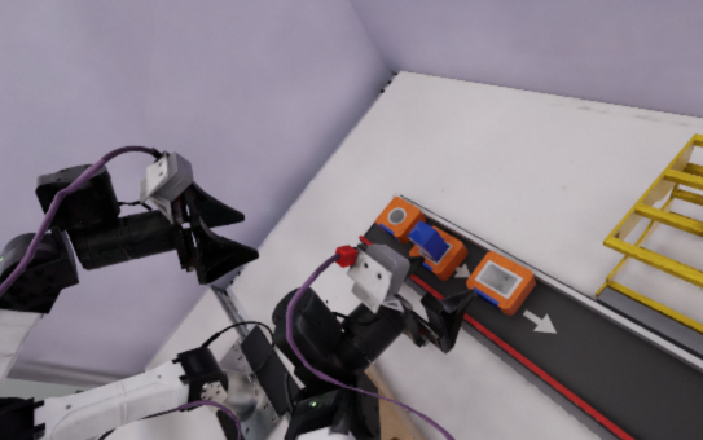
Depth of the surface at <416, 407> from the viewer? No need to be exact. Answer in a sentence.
Along the camera's viewing axis, the surface at <416, 407> is 54 cm out.
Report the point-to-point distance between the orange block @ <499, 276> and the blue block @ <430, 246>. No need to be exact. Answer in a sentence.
Measured in 3D, the distance from the orange block @ <499, 276> to the blue block @ <430, 246> is 10 cm.
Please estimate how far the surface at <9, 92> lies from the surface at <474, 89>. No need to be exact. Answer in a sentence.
The segment joining the surface at <9, 92> and the surface at <474, 89> has a length of 83 cm.
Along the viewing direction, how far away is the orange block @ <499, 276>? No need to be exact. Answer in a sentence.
The orange block @ <499, 276> lies at roughly 52 cm from the camera.
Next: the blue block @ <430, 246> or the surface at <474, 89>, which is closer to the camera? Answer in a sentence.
Checking the blue block @ <430, 246> against the surface at <474, 89>, the one with less depth is the blue block @ <430, 246>.
